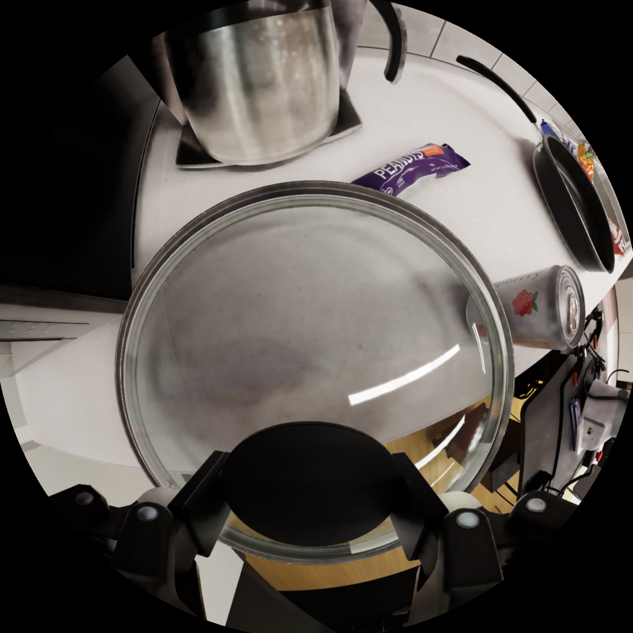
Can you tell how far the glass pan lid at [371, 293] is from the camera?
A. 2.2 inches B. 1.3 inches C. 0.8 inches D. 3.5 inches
D.
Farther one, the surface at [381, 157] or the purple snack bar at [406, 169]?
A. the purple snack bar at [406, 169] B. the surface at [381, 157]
B.
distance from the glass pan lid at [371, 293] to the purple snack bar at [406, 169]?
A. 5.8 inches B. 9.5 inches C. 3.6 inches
A.
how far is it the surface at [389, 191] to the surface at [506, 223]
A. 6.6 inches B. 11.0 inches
A.
